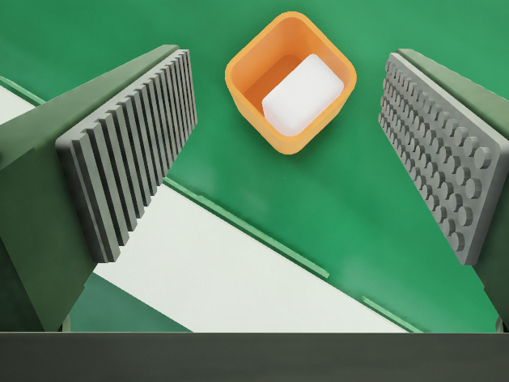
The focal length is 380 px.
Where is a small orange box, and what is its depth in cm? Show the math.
Position in the image: (294, 74)
Opposite edges: (248, 121), (331, 42)
Size in pixels = sqrt((331 - 248)**2 + (121 - 42)**2) = 115 px
True size ~ 3.8 cm
Depth = focal length * true size / size in pixels = 380 * 3.8 / 115 = 12.6 cm
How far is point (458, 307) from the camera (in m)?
0.151
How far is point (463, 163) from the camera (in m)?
0.063
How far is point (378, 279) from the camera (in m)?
0.150
